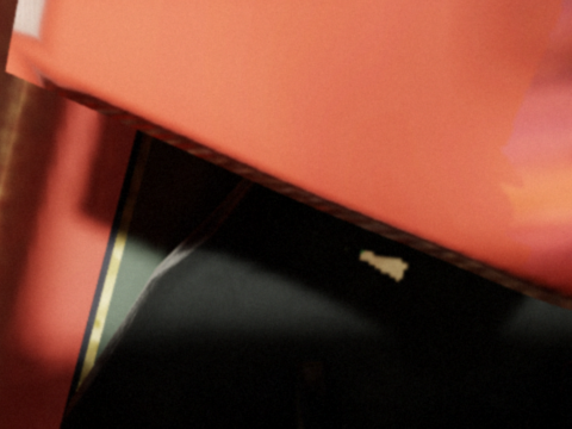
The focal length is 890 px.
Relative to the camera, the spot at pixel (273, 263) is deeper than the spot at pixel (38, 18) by 5.2 centimetres.
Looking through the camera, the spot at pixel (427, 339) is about 16.6 centimetres away.
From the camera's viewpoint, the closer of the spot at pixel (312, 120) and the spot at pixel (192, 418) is the spot at pixel (312, 120).
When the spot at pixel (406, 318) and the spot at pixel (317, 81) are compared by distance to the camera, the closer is the spot at pixel (317, 81).
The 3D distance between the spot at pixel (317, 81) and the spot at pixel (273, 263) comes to 6.7 centimetres.
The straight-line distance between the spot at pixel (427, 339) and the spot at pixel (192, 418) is 4.8 centimetres.
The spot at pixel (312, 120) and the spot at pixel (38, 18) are 3.8 centimetres apart.
